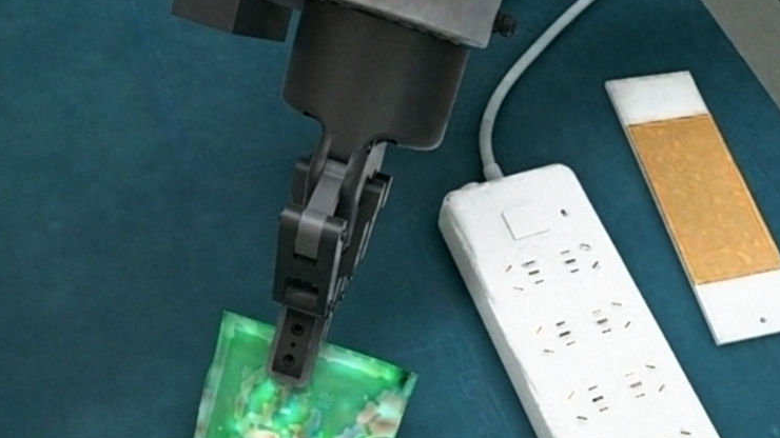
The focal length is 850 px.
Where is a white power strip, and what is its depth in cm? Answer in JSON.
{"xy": [526, 265], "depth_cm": 50.3}
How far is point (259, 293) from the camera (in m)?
0.498
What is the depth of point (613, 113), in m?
0.605
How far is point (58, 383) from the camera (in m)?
0.455
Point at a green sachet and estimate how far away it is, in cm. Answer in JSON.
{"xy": [262, 437], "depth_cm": 42.8}
